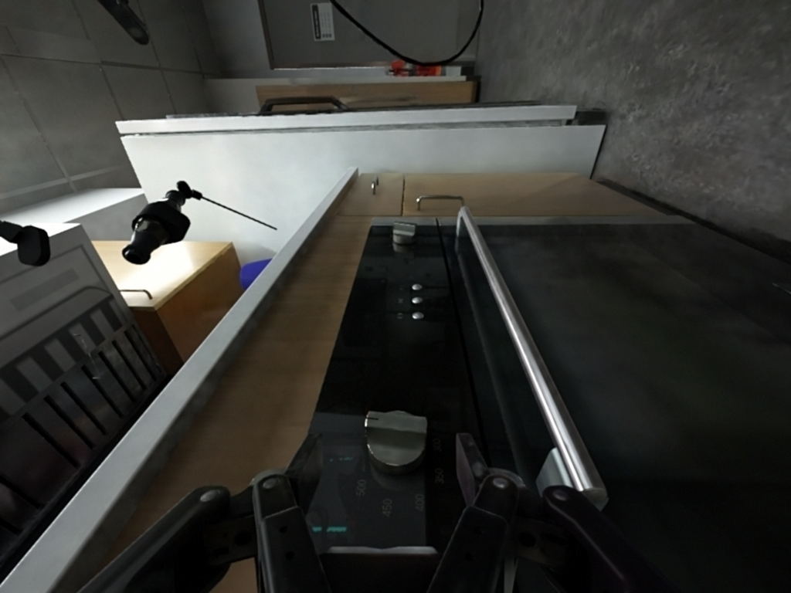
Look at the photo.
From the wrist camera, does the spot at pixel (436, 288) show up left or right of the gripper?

Right.

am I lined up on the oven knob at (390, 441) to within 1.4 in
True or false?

True.

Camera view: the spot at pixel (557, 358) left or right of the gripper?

Right.

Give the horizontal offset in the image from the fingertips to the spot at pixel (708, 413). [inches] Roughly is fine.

9 in to the right.

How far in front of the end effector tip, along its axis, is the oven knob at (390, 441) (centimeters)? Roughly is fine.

About 3 cm.

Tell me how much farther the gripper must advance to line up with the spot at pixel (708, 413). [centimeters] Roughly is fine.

About 7 cm.

